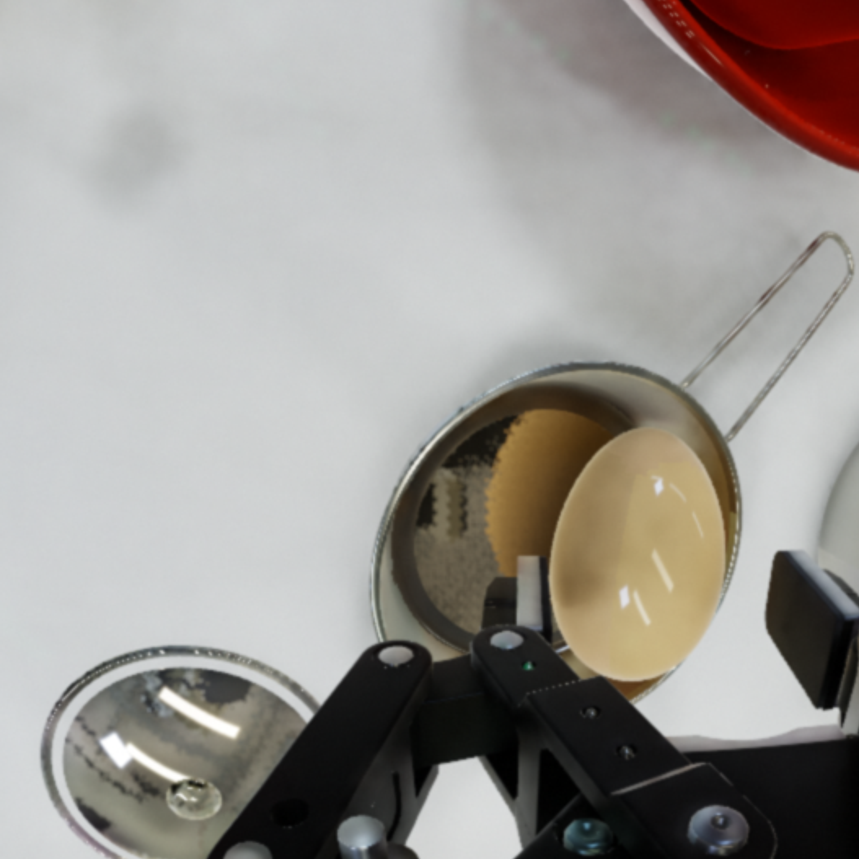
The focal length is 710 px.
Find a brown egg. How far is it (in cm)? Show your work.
Pixel: (616, 615)
Endpoints: (637, 428), (637, 681)
Span in pixels = 681 - 428 = 253 px
Real span: about 6.2 cm
Distance = focal length * real span / span in pixels = 710 * 6.2 / 253 = 17.4 cm
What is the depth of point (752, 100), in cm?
12.0
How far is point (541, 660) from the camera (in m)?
0.11
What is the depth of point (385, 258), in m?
0.16
